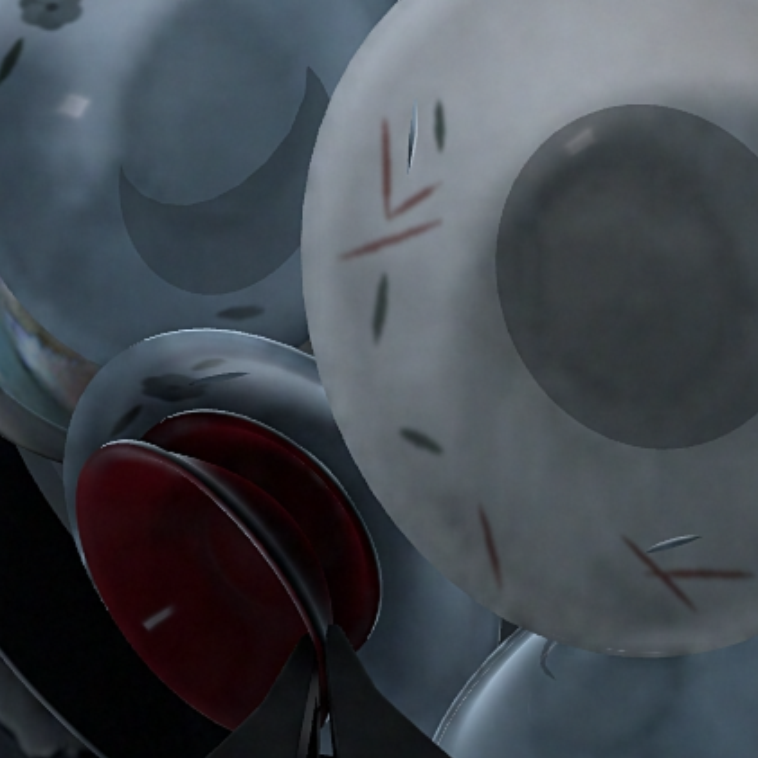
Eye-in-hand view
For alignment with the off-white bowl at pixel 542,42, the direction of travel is right.
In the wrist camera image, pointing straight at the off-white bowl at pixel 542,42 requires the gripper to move up.
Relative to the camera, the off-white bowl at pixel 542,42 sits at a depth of 7 cm.
